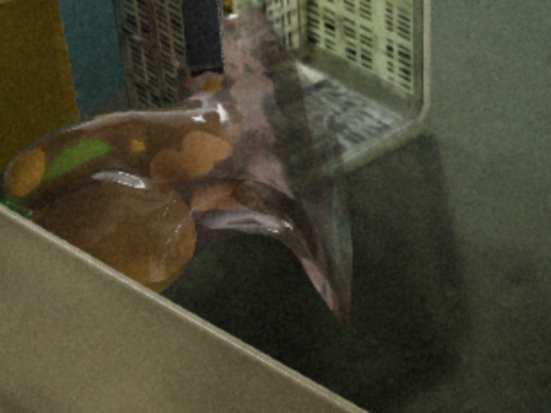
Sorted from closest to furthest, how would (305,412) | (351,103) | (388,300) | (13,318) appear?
(305,412) < (13,318) < (388,300) < (351,103)

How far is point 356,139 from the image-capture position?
2.444 metres

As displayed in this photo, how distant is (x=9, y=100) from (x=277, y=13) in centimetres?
123.1

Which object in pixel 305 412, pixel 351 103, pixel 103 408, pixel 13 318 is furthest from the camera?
pixel 351 103

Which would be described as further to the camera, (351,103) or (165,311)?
(351,103)

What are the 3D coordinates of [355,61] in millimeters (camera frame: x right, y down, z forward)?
(144, -262, 2564)

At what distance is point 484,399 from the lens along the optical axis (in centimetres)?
193.5

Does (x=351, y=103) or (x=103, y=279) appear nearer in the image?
(x=103, y=279)

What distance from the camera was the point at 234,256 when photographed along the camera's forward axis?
7.303ft

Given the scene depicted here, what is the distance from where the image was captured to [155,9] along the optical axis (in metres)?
2.237

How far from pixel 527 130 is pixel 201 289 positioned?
666 mm

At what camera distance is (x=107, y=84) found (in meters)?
2.673

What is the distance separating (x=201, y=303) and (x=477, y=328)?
0.413 m

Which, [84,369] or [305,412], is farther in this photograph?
[84,369]

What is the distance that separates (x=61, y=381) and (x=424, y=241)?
6.265 ft

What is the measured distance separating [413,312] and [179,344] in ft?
5.861

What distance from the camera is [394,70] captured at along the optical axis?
98.00 inches

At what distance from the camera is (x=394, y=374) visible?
1.986 m

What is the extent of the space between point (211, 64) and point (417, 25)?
1.605 metres

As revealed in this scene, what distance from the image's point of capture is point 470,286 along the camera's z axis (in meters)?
2.127

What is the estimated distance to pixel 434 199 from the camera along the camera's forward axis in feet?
7.568

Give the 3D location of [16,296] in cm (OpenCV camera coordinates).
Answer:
(-6.3, 2.2, 34.9)

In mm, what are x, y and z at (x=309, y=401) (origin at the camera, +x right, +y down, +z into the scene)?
(7, 41, 298)
